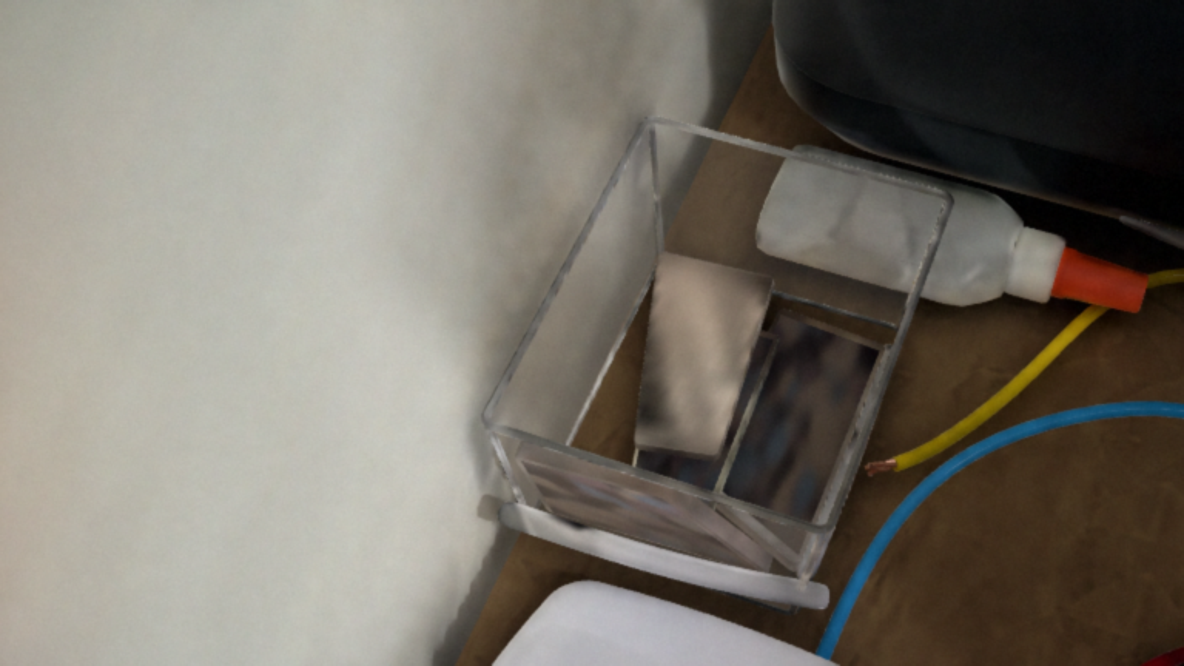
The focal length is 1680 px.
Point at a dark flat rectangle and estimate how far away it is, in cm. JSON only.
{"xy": [828, 369], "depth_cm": 45.7}
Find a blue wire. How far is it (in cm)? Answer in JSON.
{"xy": [958, 464], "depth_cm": 43.5}
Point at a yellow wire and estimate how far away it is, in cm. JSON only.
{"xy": [911, 457], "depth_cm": 44.0}
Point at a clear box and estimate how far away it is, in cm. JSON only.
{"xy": [888, 228], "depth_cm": 45.1}
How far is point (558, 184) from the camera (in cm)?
41.4
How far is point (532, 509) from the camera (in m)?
0.412
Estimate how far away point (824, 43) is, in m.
0.465
